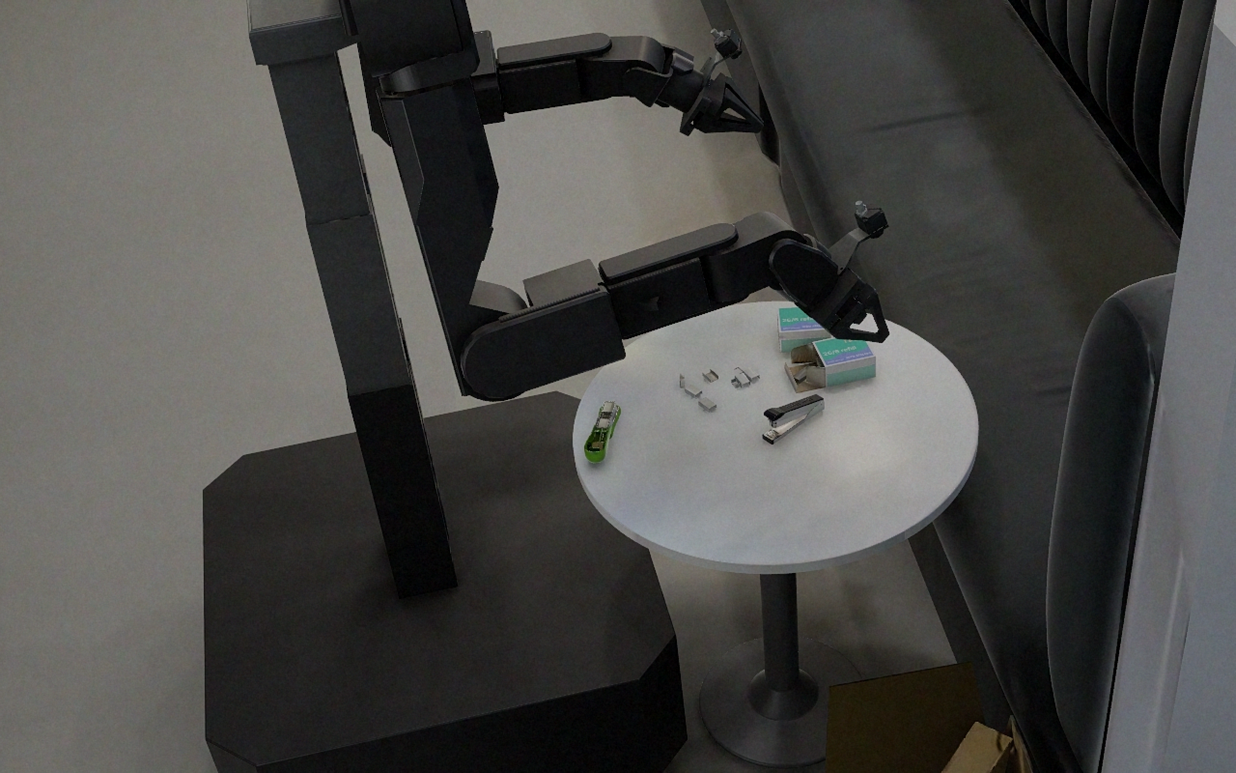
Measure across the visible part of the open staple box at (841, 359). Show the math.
Actual span ≈ 11.5 cm
Endpoints: (785, 371), (874, 353)
Span in the image = √((874 - 785)² + (371 - 353)²) = 91 px
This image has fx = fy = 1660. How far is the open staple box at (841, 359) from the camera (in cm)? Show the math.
Depth = focal length · actual span / span in the image = 1660 · 11.5 / 91 = 209.8 cm
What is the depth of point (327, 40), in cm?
172.6
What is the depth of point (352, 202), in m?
1.859
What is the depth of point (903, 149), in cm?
264.7
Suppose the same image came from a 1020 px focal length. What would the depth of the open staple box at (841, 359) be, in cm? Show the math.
Depth = focal length · actual span / span in the image = 1020 · 11.5 / 91 = 128.9 cm
